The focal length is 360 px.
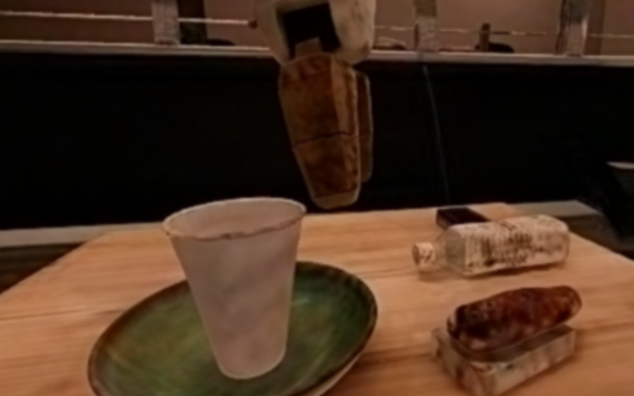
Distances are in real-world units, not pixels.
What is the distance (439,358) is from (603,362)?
5.33 inches

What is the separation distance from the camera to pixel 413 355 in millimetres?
302

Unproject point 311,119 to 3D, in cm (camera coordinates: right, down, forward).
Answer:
(0.0, -4.9, 22.5)

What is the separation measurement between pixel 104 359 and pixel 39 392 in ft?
0.285

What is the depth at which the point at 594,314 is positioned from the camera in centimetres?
32.3

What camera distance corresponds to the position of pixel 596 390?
23.8 cm

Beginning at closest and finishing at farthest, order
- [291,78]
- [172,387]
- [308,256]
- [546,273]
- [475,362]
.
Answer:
1. [291,78]
2. [475,362]
3. [172,387]
4. [546,273]
5. [308,256]

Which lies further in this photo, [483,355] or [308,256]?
[308,256]

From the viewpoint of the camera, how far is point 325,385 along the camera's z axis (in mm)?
226

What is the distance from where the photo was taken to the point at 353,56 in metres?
0.255

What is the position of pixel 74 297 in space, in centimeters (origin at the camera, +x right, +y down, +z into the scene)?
(-27.4, 11.6, 47.3)

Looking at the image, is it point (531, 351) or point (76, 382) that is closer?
point (531, 351)

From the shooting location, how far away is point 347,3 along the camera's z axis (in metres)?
0.217

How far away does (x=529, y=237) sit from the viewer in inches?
16.45

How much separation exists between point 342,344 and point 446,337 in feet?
0.282

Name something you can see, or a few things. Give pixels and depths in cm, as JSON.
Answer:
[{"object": "beige rectangular block", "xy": [472, 373], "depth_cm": 24.9}, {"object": "translucent plastic cup", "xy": [235, 274], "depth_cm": 25.0}, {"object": "green ceramic bowl", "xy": [175, 373], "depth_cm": 30.2}, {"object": "reddish-brown curved cylinder", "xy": [518, 310], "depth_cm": 25.4}]

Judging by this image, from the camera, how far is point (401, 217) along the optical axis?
690 millimetres

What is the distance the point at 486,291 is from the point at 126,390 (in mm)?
345
